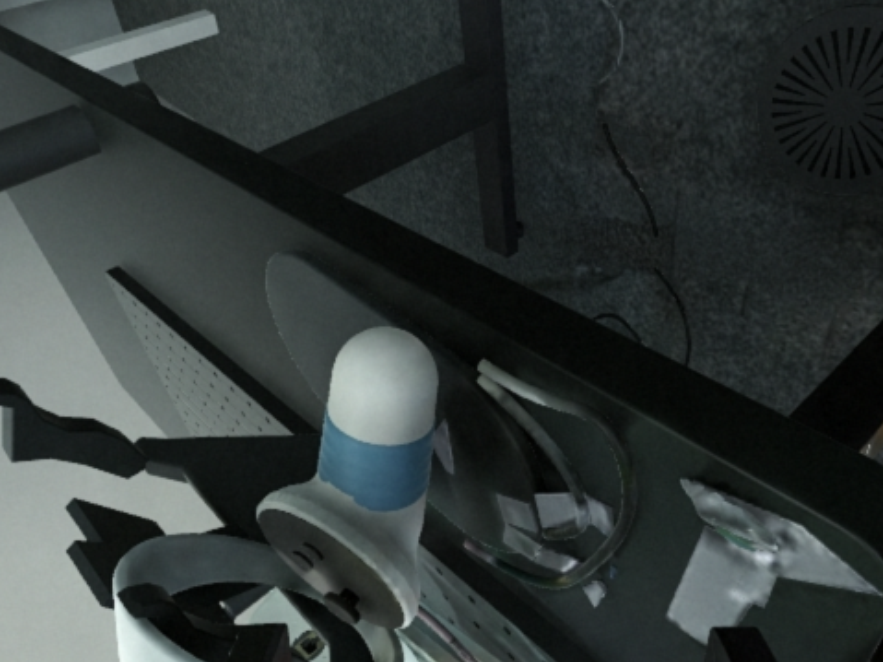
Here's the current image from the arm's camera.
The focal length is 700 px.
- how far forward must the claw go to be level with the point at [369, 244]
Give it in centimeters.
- 18.5 cm
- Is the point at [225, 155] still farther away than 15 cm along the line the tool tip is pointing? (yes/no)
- yes
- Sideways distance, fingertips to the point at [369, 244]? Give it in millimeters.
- left by 40 mm
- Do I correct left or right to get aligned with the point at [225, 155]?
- left
